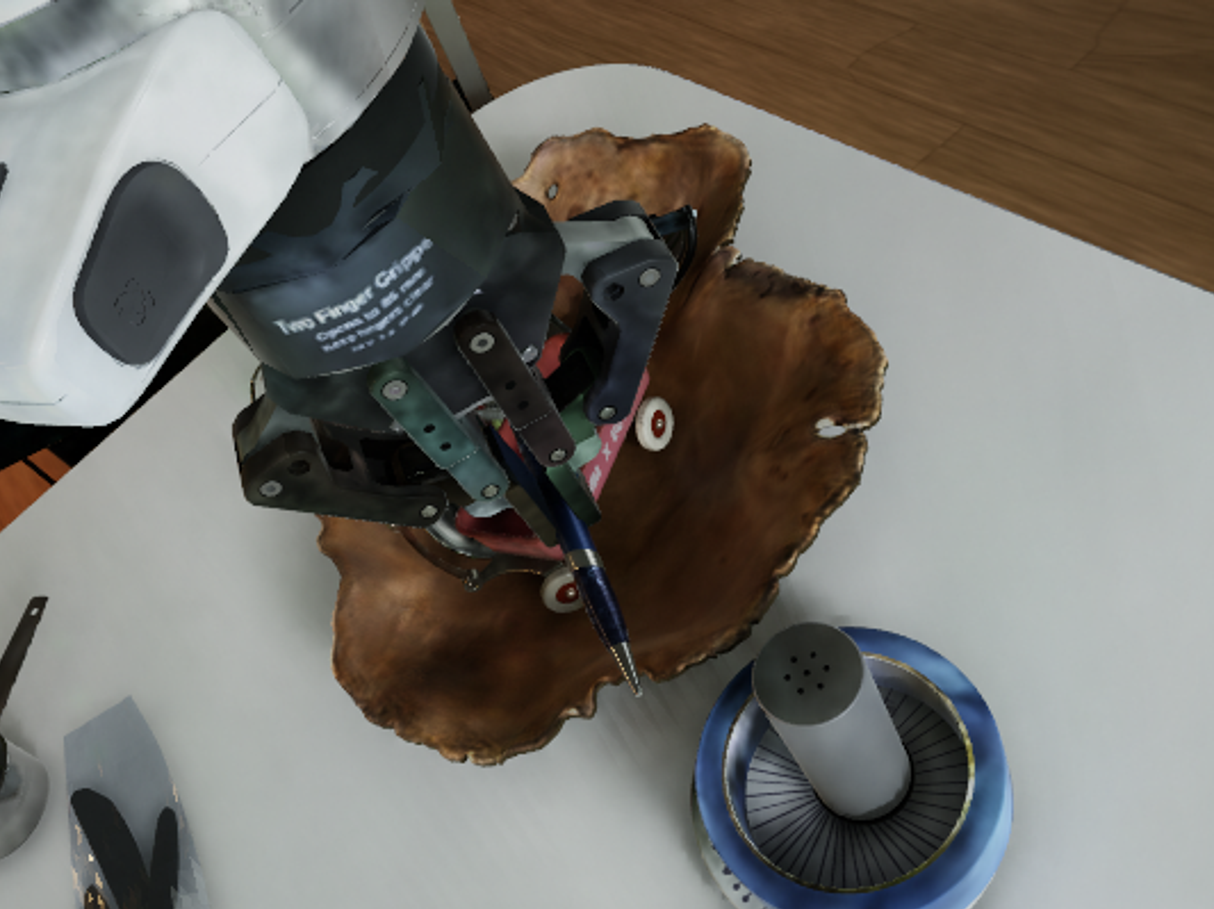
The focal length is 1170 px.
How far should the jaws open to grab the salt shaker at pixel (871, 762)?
30 mm

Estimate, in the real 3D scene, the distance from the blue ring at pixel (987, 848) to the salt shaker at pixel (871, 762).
40 mm

